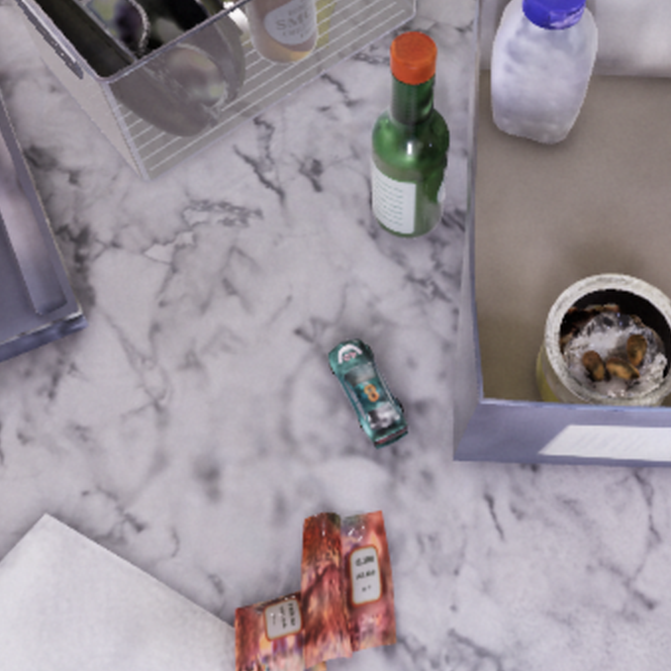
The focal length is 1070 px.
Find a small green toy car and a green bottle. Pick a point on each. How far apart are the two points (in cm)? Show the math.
Small green toy car: at (369, 400), depth ≈ 65.1 cm
Green bottle: at (408, 196), depth ≈ 67.6 cm
Gap across the image ≈ 12.7 cm
Depth gap = 67.6 − 65.1 = 2.5 cm
Distance = √(gap across the image² + depth gap²) = √(12.7² + 2.5²) = 12.9 cm
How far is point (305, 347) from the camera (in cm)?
68.6
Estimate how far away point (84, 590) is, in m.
0.599
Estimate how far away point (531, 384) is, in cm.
68.0
